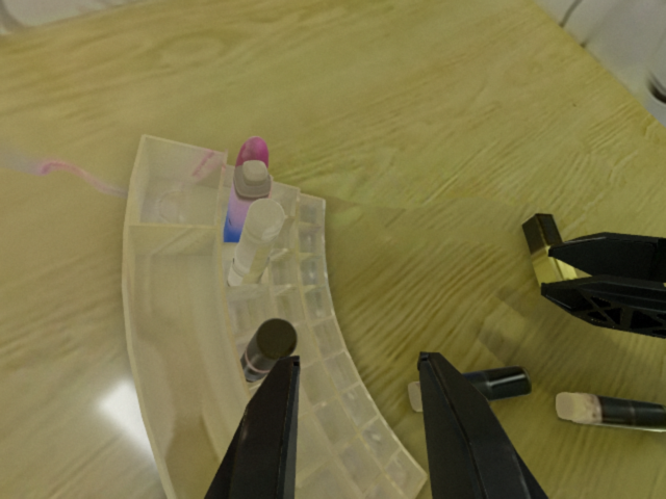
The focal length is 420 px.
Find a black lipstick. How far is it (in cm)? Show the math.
Position in the image: (613, 411)
Edges: (555, 405), (636, 414)
Span in pixels = √((636 − 555)² + (414 − 405)²) = 81 px
Real span ≈ 5.7 cm
Distance = focal length × real span ÷ span in pixels = 420 × 5.7 ÷ 81 = 29.6 cm
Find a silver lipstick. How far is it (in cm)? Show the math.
Position in the image: (252, 257)
Edges: (242, 231), (274, 242)
Span in pixels = √((274 − 242)² + (242 − 231)²) = 34 px
Real span ≈ 1.6 cm
Distance = focal length × real span ÷ span in pixels = 420 × 1.6 ÷ 34 = 19.8 cm
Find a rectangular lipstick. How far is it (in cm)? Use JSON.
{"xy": [545, 226], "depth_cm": 35.5}
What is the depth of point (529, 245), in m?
0.36
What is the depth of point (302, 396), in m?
0.23
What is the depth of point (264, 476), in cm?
6.6
